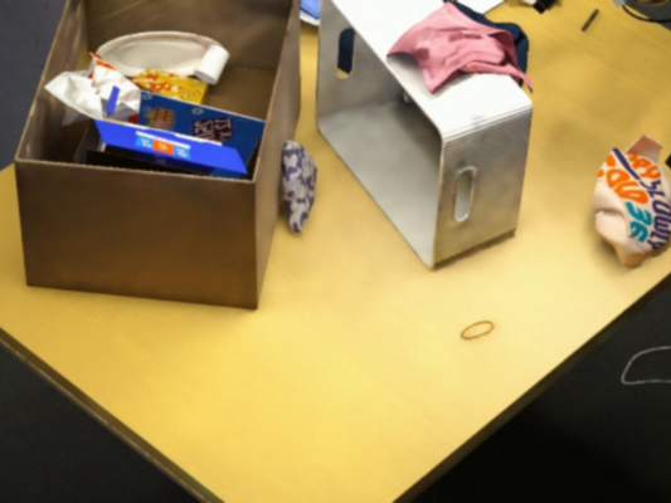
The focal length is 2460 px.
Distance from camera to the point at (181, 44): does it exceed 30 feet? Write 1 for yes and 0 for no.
0
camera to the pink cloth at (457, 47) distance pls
12.1 feet.
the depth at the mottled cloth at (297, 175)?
12.5 feet.
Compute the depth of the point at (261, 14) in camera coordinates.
12.8 feet.
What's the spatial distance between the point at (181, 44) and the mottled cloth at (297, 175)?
1.0 feet.
